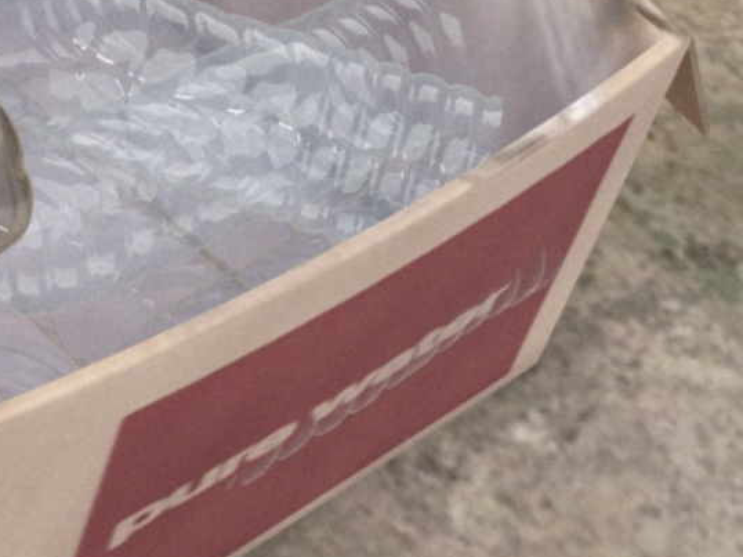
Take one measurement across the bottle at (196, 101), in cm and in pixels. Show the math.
Real size ~ 5.9 cm
Endpoints: (169, 185), (225, 13)
Size in pixels = sqrt((225 - 169)**2 + (185 - 13)**2) = 181 px
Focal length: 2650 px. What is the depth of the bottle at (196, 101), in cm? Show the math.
Depth = focal length * real size / size in pixels = 2650 * 5.9 / 181 = 86.4 cm
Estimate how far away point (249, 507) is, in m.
0.894
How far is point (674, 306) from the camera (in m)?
1.055
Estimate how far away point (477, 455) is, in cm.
98.1
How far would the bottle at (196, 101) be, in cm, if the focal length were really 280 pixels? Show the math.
Depth = focal length * real size / size in pixels = 280 * 5.9 / 181 = 9.1 cm
